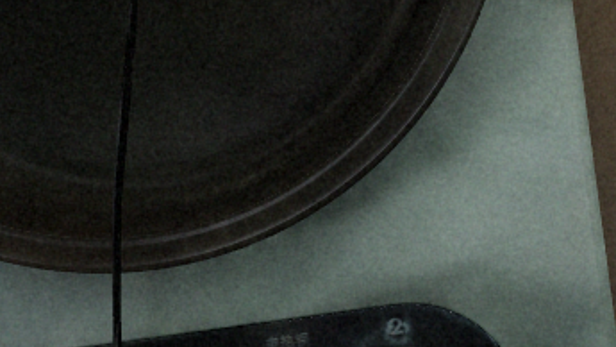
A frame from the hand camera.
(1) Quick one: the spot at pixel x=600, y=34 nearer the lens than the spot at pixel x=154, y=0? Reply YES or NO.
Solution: NO
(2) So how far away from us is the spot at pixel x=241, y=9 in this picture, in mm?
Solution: 171 millimeters
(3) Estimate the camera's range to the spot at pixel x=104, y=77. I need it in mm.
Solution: 176 millimeters
